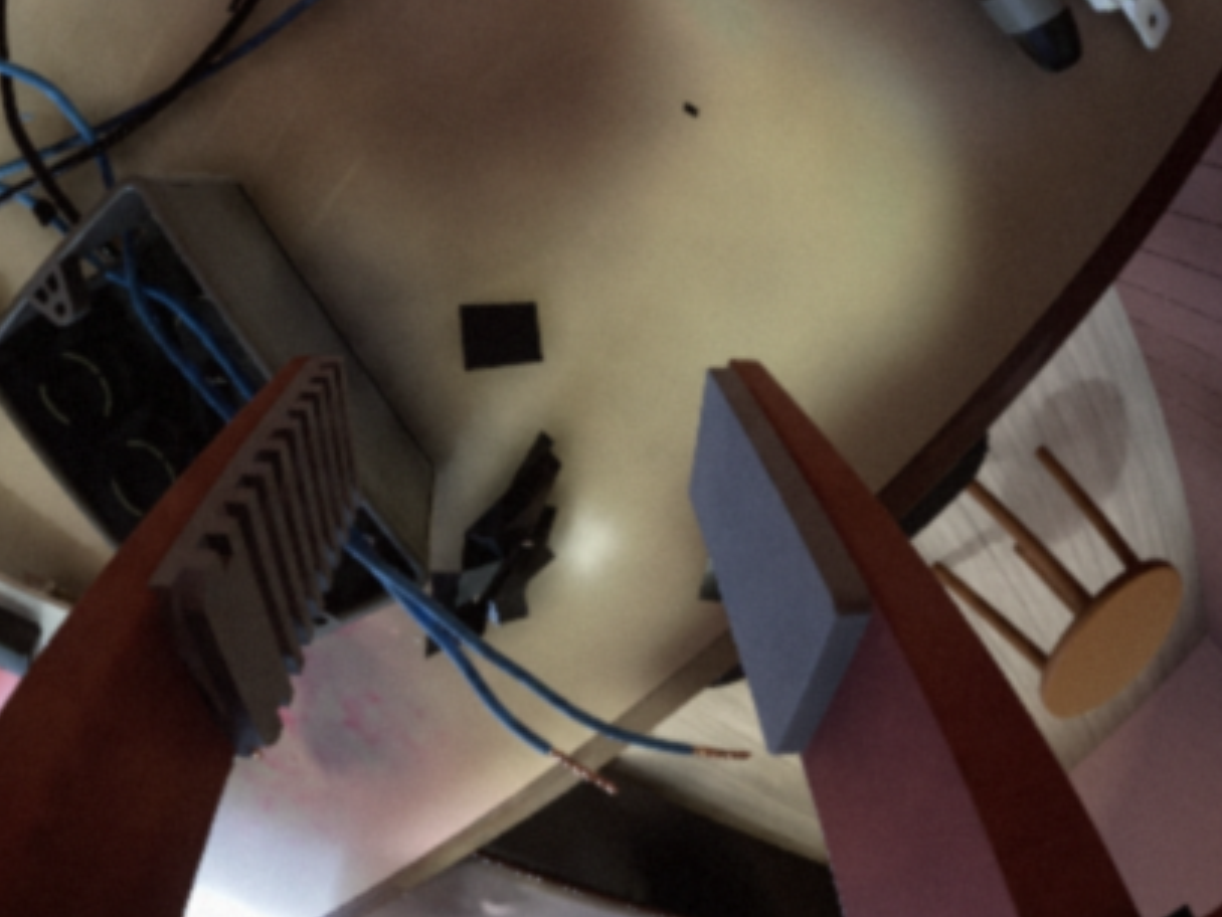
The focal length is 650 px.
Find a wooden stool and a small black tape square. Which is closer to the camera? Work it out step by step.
Wooden stool: pixel (1114, 625), depth ≈ 70.8 cm
Small black tape square: pixel (481, 348), depth ≈ 15.9 cm
Depths: 15.9 < 70.8
Closer to the camera: small black tape square
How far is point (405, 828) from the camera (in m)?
0.27
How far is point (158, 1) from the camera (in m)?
0.11
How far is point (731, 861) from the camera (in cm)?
143.4
